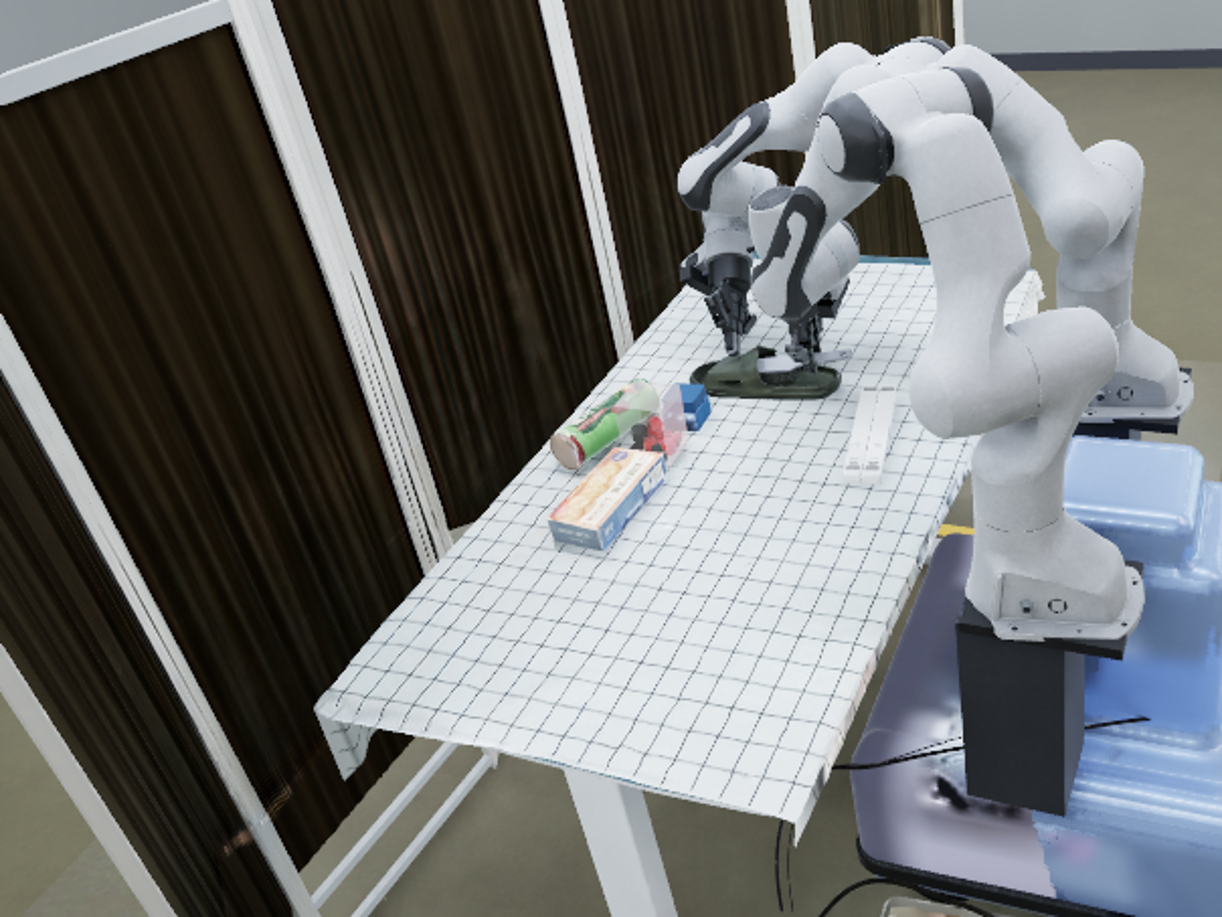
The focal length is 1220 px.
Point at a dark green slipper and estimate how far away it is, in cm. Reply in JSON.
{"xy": [828, 379], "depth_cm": 209.8}
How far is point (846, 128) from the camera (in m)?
1.394
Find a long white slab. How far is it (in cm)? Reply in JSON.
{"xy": [860, 454], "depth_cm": 188.4}
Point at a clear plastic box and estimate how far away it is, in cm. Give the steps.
Pixel: (640, 415)
Edge pixels: (619, 431), (685, 420)
Size in pixels = √((685 - 619)² + (431 - 420)²) = 67 px
True size ≈ 11.0 cm
Distance = focal length × true size / size in pixels = 1220 × 11.0 / 67 = 200.3 cm
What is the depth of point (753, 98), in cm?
255.8
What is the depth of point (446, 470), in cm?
269.0
